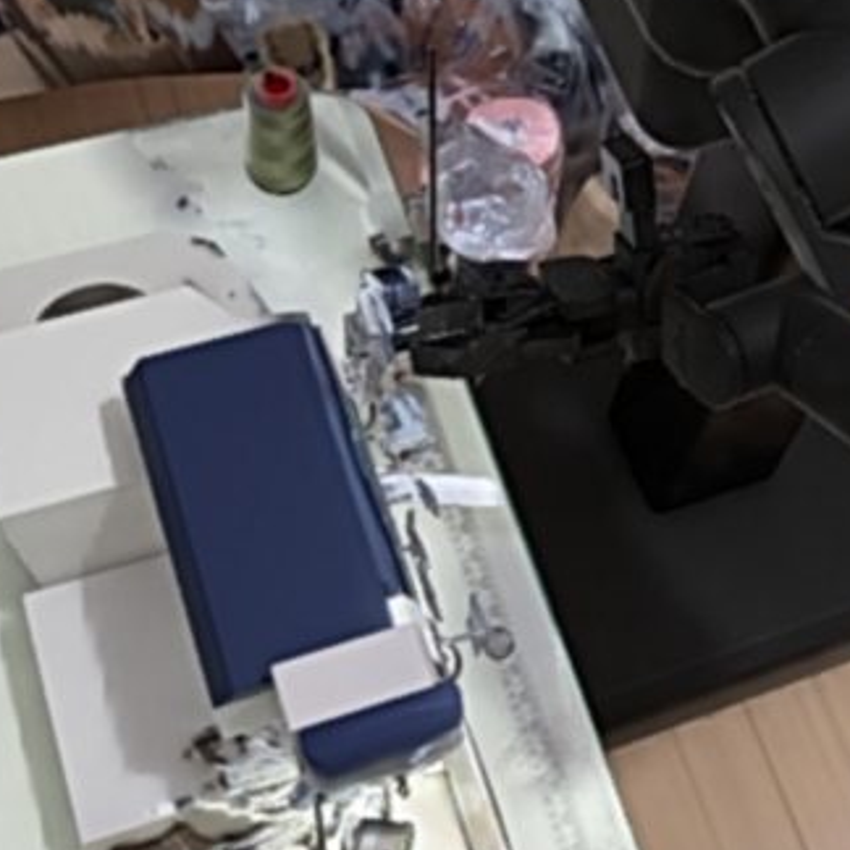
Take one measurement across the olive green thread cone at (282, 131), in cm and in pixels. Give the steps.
Real size ≈ 6.0 cm
Opposite edges: (243, 131), (314, 131)
Size in the image = 314 - 243 = 71 px
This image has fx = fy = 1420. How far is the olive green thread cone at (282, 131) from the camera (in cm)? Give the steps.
Distance from the camera = focal length · real size / size in the image = 1420 · 6.0 / 71 = 120.0 cm
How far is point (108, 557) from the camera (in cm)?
102.4
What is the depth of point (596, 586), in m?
1.626
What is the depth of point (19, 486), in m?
0.917
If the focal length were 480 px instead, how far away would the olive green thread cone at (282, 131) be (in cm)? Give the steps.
Distance from the camera = focal length · real size / size in the image = 480 · 6.0 / 71 = 40.6 cm
